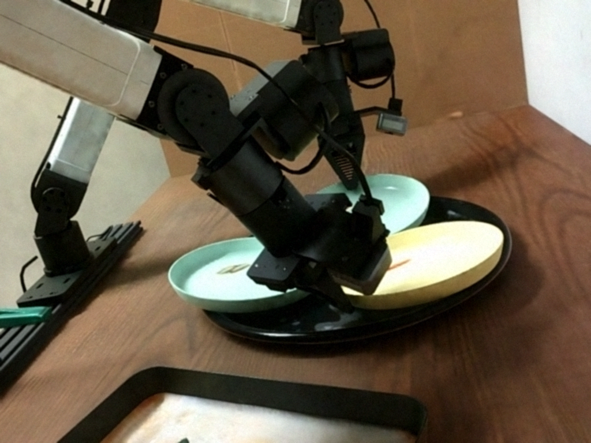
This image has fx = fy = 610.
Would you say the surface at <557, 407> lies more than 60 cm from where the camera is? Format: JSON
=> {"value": false}
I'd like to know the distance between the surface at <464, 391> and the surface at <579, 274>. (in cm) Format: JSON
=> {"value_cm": 21}
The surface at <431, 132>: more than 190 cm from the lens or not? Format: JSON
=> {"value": false}
